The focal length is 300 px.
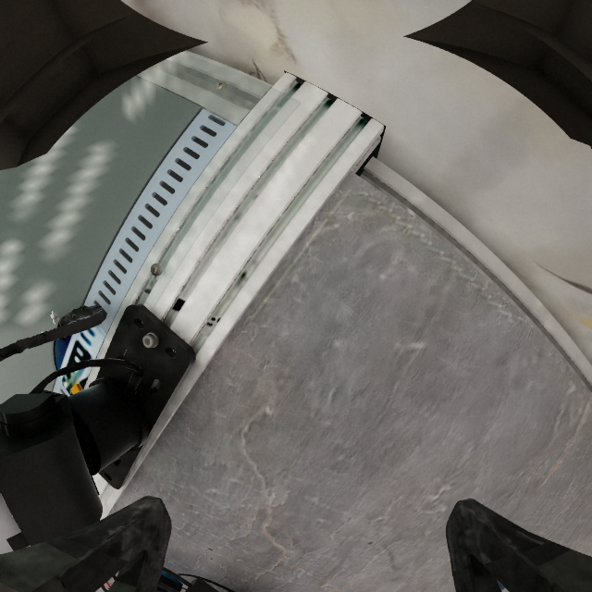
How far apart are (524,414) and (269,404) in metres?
0.209

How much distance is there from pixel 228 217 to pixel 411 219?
0.419ft

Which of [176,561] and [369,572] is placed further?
[176,561]

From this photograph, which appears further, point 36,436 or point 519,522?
point 519,522

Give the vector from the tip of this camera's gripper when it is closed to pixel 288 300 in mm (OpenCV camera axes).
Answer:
(-9, -69, 133)

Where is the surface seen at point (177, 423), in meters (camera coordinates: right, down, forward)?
(-0.101, 0.108, 0.229)

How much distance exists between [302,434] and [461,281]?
0.161 metres

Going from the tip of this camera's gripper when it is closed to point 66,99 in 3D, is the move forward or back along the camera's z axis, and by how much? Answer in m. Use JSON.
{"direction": "back", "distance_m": 0.065}

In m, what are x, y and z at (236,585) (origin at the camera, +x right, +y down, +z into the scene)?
(-0.071, 0.343, 0.239)

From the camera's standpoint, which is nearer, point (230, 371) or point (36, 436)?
point (36, 436)

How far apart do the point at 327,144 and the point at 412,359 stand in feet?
0.527

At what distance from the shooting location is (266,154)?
200 millimetres

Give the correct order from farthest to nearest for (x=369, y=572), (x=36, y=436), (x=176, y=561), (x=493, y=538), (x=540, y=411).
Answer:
(x=176, y=561) → (x=369, y=572) → (x=540, y=411) → (x=36, y=436) → (x=493, y=538)

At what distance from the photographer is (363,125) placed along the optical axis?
0.194 m

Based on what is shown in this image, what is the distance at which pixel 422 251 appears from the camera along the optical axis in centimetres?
19.4

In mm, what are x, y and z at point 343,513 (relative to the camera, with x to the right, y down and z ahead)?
(41, 187, 213)

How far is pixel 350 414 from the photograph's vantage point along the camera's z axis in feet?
0.681

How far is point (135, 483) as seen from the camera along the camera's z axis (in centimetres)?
24.4

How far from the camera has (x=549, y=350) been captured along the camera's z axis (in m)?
0.181

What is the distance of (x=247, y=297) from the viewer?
0.208 metres

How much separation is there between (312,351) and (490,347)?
133 mm

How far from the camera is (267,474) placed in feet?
0.722

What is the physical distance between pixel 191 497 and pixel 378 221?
29.0 centimetres

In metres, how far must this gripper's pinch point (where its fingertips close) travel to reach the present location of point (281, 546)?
0.227

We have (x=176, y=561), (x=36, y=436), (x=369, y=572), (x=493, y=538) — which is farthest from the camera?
(x=176, y=561)

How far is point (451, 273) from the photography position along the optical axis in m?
0.191

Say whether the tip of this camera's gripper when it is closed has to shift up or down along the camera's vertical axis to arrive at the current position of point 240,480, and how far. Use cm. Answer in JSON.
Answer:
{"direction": "down", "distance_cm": 8.6}
